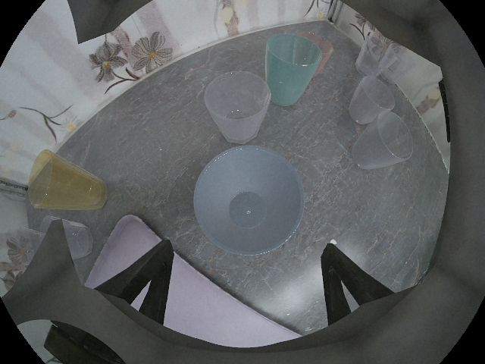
### Must the end effector translate rightward to align with the frosted clear glass at (367, 152)? Write 1 for yes and 0 for no.
1

### Quick check: fingertips to the frosted clear glass at (367, 152), along the approach axis, how far? Use a full sentence.
Along where the gripper points, the separation between its tips and the frosted clear glass at (367, 152) is 160mm.

### Ignoring left-right and up-down, how far ahead of the fingers along the gripper's pointing direction is the blue glass at (258, 183)? Use a full sentence.
The fingertips would draw level with the blue glass at (258, 183) after a forward move of 126mm.

### Is the teal glass at (283, 73) located on the left relative to the gripper in this image? Write 1 for yes and 0 for no.
0

